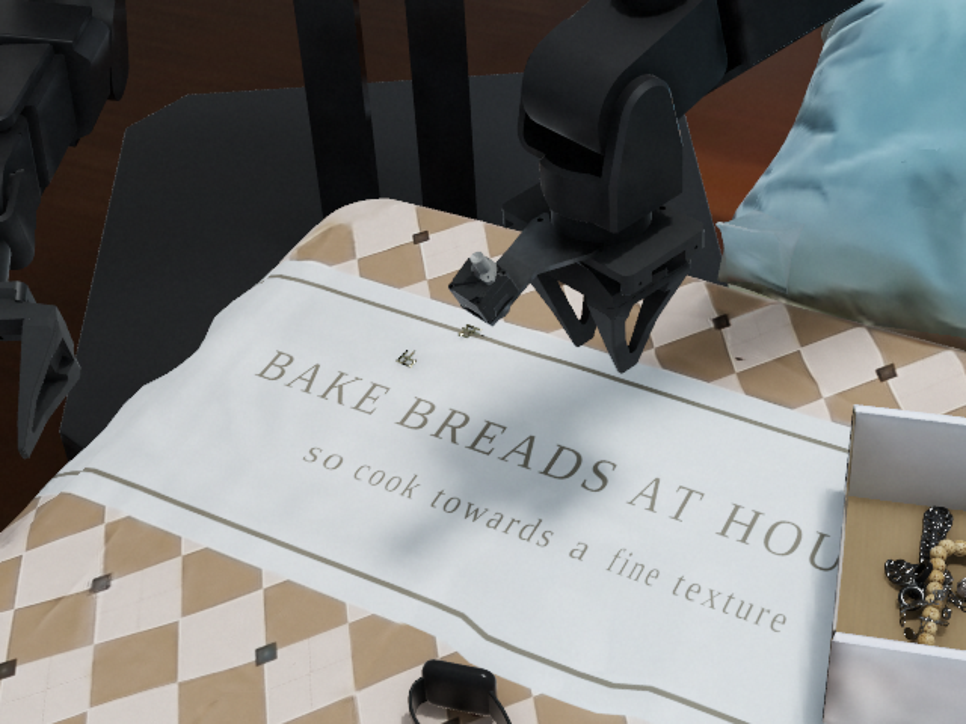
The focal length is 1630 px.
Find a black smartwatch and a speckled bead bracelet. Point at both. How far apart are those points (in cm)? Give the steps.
Black smartwatch: pixel (455, 693), depth ≈ 89.0 cm
Speckled bead bracelet: pixel (938, 558), depth ≈ 95.0 cm
Offset in the image plane ≈ 28.8 cm
Depth offset = 95.0 - 89.0 = 6.0 cm
Total distance = sqrt(offset in the image plane^2 + depth offset^2) = sqrt(28.8^2 + 6.0^2) = 29.4 cm
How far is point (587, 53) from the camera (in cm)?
84.4
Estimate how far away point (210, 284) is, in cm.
155.8
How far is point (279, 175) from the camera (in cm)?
169.2
